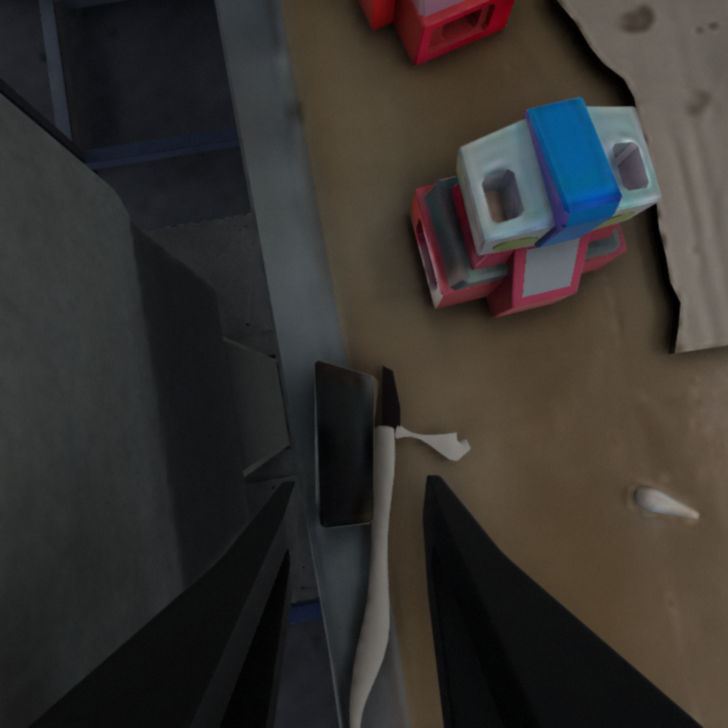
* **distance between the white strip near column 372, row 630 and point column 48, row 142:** 6.7 in
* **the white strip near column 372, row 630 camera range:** 5.0 in
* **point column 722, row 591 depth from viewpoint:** 5.3 in
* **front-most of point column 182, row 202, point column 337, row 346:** point column 337, row 346
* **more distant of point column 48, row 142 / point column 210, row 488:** point column 210, row 488
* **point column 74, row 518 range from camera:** 5.2 in
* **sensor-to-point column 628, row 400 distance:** 5.4 in
